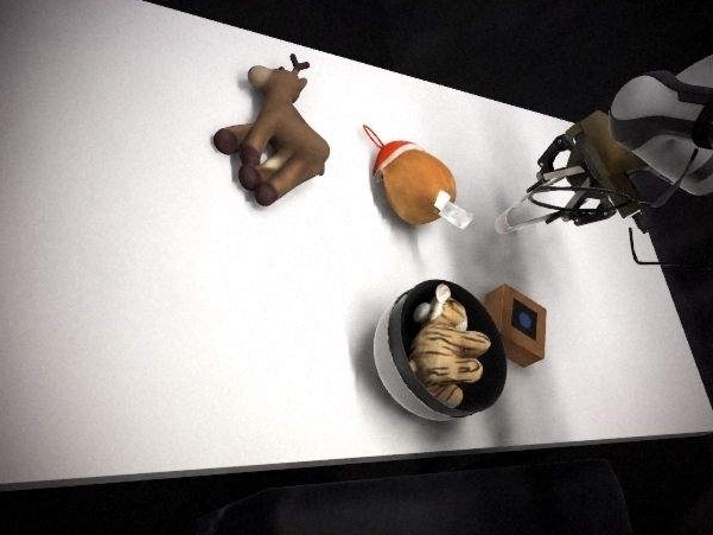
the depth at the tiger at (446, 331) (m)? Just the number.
1.00
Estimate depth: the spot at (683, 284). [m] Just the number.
1.74
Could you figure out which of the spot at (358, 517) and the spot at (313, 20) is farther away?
spot at (313, 20)
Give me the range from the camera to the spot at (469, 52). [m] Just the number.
2.36
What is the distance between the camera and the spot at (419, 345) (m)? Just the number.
1.00
